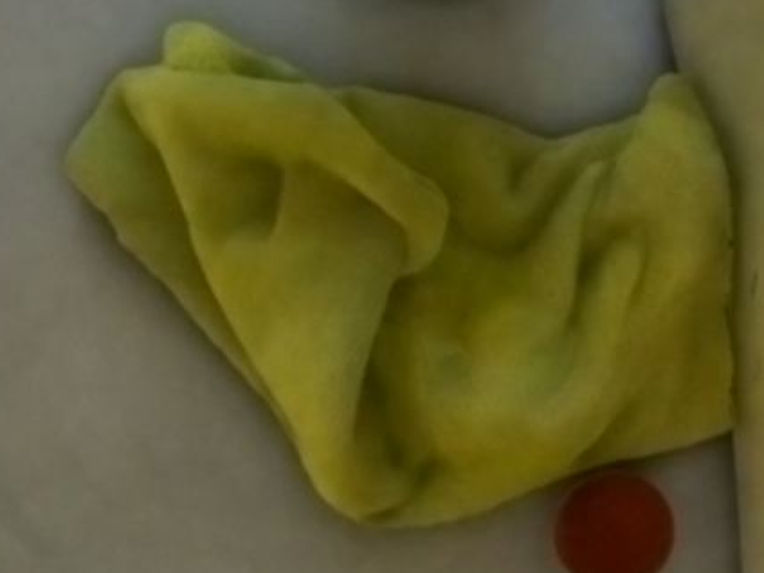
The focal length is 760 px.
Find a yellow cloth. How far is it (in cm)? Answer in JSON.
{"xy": [395, 291], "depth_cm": 23.1}
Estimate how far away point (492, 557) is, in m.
0.270
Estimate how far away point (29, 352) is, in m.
0.272
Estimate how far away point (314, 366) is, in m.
0.215
